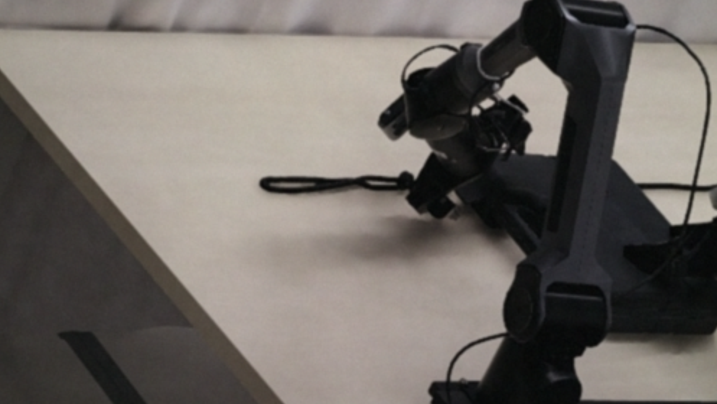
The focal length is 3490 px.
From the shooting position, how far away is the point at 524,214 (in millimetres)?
3904

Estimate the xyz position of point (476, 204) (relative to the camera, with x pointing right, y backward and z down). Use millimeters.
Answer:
(133, -3933, 2)

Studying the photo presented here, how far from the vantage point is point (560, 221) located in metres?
3.436

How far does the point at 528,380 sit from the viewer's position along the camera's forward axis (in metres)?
3.447

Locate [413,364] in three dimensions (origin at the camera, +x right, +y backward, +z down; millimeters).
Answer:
(56, -3597, 167)

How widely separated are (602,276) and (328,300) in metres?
0.329

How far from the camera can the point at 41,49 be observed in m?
3.852

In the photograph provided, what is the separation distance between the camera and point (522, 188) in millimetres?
3899

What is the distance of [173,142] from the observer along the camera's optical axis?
3794mm

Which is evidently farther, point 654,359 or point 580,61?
point 654,359

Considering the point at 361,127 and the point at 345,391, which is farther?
the point at 361,127

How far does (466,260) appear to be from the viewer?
3.832m

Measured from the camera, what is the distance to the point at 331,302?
3.637 meters

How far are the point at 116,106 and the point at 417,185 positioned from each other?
340mm

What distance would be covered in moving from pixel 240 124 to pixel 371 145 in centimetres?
17.1

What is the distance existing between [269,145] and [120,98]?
0.176 meters

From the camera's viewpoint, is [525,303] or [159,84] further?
[159,84]
